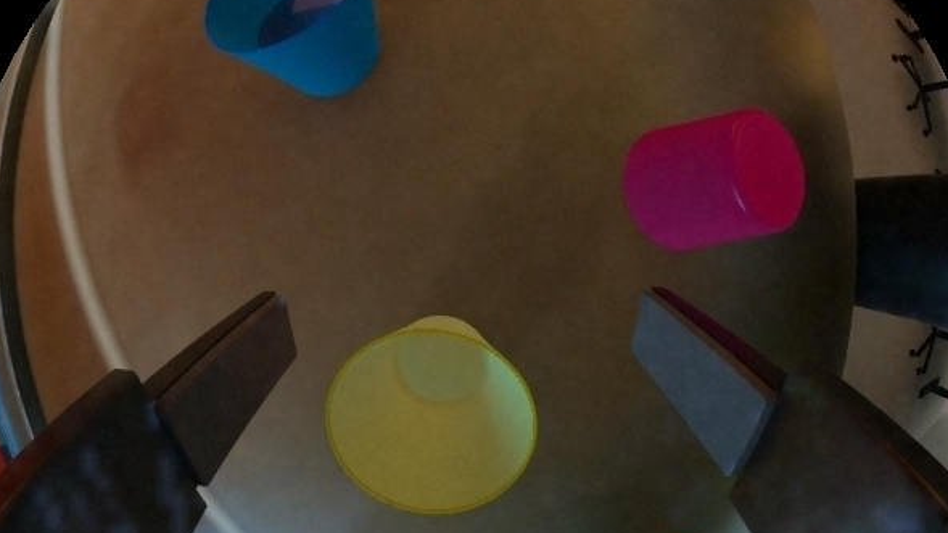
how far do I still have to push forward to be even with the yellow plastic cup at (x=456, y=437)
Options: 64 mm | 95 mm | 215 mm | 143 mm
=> 64 mm
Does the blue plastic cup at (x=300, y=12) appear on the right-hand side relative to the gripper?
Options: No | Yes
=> No
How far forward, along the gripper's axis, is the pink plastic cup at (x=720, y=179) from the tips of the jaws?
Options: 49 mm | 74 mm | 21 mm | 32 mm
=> 49 mm
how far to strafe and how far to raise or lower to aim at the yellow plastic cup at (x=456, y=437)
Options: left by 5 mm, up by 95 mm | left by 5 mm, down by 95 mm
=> left by 5 mm, down by 95 mm
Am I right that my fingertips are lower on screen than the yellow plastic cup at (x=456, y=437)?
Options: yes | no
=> no
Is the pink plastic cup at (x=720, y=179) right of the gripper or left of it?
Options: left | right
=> right
